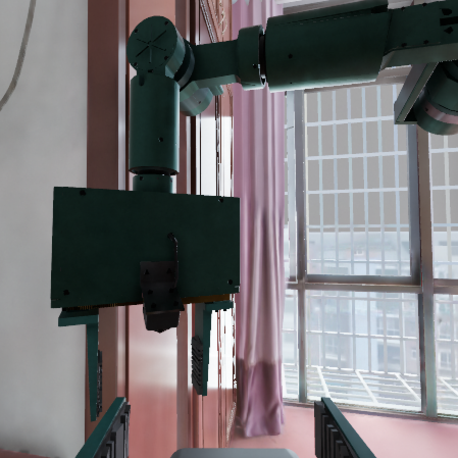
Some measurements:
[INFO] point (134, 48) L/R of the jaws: Left
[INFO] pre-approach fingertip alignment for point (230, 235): Right: 1.0 cm, up: 8.1 cm
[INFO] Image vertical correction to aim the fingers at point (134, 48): Up
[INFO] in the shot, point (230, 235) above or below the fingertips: Above
